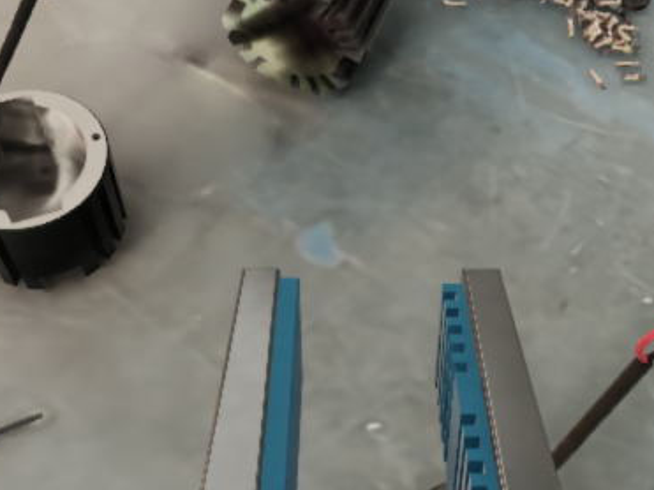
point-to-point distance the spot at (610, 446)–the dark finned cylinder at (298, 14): 16.8cm
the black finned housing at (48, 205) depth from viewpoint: 29.6cm
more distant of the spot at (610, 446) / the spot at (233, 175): the spot at (233, 175)
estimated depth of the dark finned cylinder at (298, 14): 30.8cm
